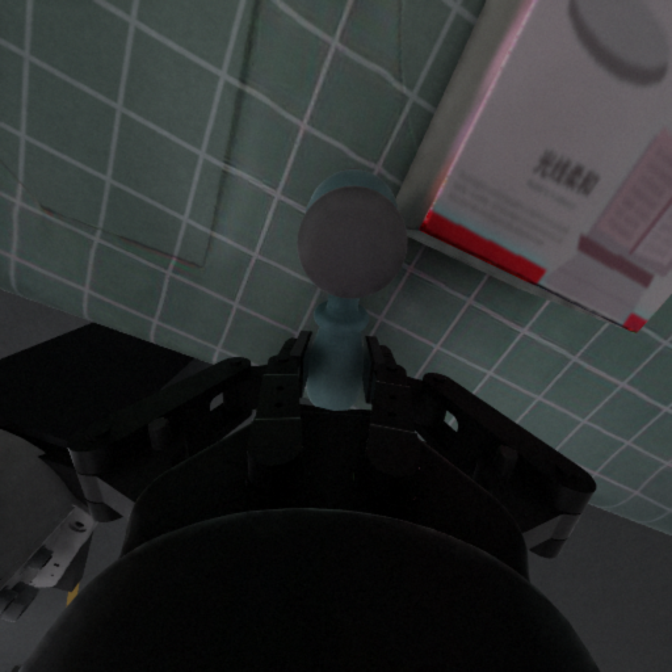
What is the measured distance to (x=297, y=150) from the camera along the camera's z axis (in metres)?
0.158

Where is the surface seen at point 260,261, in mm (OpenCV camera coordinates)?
(-50, -49, 182)

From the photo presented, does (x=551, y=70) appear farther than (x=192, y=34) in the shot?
No

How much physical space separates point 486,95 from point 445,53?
0.093 meters

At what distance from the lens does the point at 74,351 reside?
13.09 inches

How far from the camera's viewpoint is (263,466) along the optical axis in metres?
0.056

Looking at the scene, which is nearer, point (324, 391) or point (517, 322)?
point (324, 391)

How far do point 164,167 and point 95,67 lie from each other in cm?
5.3

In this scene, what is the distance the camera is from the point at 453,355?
0.671ft

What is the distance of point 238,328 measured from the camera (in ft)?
0.657

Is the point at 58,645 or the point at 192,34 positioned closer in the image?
the point at 58,645

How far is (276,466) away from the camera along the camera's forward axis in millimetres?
57

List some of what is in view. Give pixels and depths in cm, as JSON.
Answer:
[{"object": "light blue handled toy", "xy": [360, 238], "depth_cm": 7.8}]

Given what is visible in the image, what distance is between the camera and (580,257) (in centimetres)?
10.0

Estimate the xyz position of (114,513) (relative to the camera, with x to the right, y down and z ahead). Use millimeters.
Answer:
(-59, 47, 74)

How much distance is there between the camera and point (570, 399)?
0.217 meters

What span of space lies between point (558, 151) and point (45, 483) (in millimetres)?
397

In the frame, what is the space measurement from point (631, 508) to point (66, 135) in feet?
1.715
